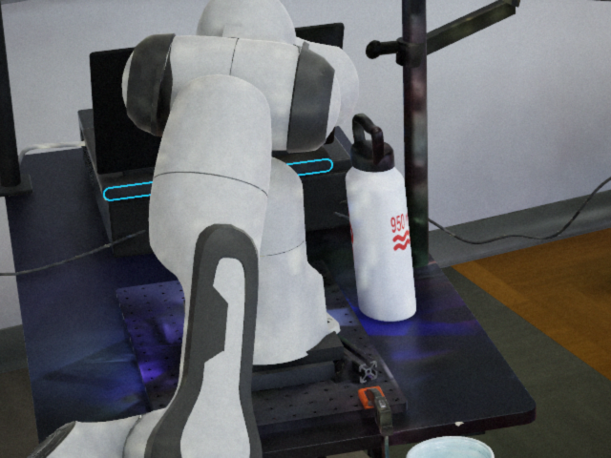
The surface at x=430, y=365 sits 2.23 metres from the camera.
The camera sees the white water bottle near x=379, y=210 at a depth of 2.29 metres.
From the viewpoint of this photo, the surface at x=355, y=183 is 2.29 metres away.
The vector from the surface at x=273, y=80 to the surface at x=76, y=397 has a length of 0.66 metres.
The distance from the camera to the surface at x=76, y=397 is 2.21 metres.
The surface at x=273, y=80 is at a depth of 1.71 metres.
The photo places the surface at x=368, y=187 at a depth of 2.28 metres.
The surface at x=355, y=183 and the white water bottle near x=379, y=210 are 0.05 metres apart.
